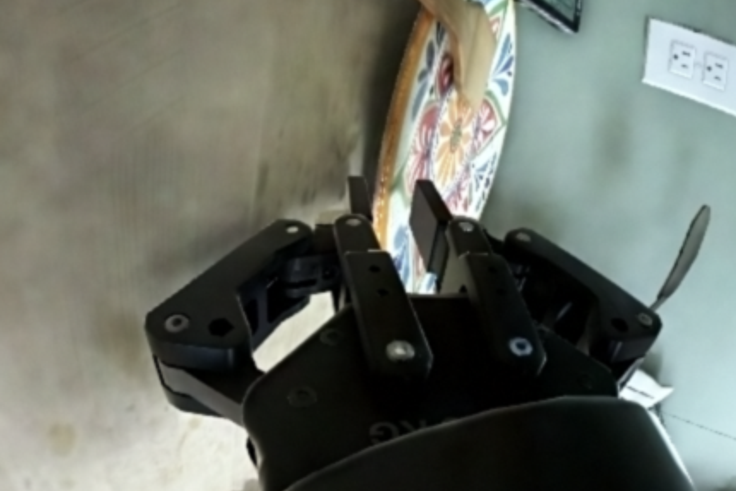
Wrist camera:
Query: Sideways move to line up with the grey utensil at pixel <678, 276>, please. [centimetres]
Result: Measured left/right from the fingertips, the grey utensil at pixel <678, 276> sits 27.8 centimetres to the right.
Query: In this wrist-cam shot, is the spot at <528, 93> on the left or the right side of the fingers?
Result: To bring the tool in line with the spot at <528, 93>, nudge it right.
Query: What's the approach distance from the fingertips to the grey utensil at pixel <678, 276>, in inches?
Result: The forward distance from the fingertips along the tool axis to the grey utensil at pixel <678, 276> is 1.9 inches.
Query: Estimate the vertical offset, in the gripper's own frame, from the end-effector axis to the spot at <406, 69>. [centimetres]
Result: For the arm to point straight at the spot at <406, 69>, its up/down shift in the tool frame is 5.2 centimetres up.
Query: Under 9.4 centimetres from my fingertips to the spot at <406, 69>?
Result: Yes.
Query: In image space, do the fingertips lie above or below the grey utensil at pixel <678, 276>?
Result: The fingertips appear above the grey utensil at pixel <678, 276> in the shot.
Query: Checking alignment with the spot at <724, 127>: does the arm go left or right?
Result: With respect to the fingers, the spot at <724, 127> is located on the right.
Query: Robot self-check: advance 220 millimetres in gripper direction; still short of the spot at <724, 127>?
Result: No.
